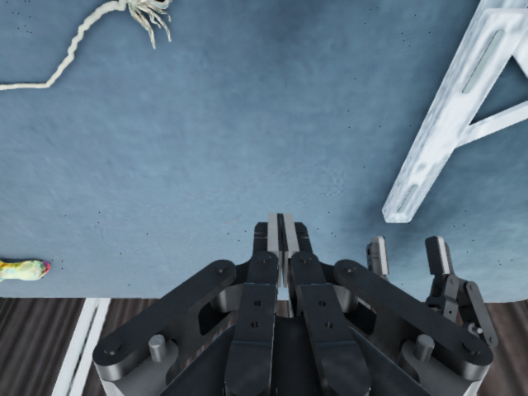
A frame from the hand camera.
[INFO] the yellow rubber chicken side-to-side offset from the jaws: 32.6 cm left.
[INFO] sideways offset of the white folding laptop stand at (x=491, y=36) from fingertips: 13.4 cm right.
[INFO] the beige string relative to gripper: 10.4 cm left, 11.3 cm up and 8.3 cm forward.
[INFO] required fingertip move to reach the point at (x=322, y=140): 4.3 cm right, 1.2 cm up and 13.1 cm forward.
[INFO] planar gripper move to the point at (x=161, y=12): 7.4 cm left and 11.0 cm up.
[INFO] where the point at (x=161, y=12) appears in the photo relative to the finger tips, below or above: Above.
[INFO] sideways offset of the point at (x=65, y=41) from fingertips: 14.5 cm left.
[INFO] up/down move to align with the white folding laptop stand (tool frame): 9.6 cm up.
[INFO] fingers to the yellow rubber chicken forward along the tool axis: 19.0 cm.
